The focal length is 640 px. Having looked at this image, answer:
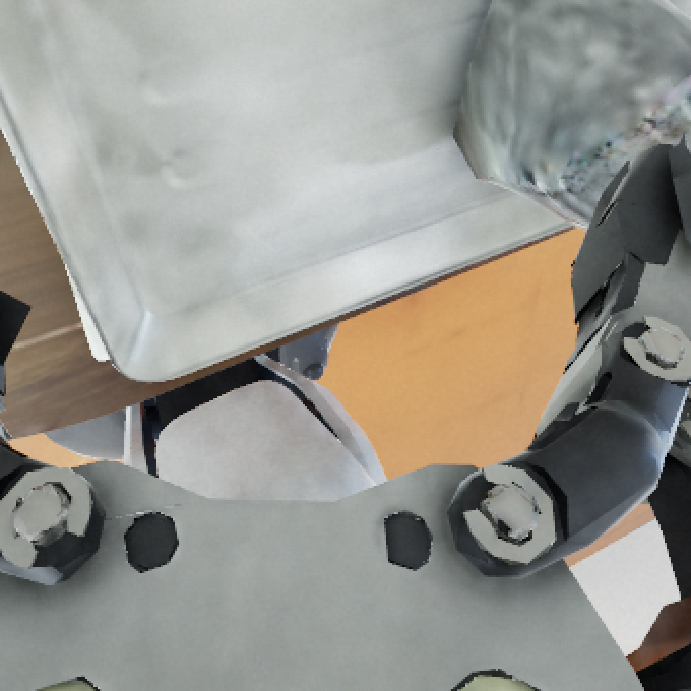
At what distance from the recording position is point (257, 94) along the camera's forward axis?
24.1 cm

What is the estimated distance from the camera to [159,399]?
96.3cm

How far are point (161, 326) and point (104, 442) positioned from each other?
0.943 metres

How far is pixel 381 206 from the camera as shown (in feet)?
1.036

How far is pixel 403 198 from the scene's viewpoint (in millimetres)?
319

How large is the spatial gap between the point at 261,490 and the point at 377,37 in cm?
39.4

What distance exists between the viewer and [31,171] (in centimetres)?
20.4

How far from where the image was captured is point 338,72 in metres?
0.251

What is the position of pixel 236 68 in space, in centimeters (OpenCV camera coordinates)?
(-4.4, -11.1, 22.9)

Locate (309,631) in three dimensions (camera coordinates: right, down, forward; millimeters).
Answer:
(-4, 25, 68)

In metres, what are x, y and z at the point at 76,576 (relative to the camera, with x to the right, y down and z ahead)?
(-0.027, 0.021, 0.067)

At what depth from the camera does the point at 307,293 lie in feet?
1.056

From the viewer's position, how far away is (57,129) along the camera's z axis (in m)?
0.208

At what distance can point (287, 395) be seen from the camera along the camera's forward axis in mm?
650
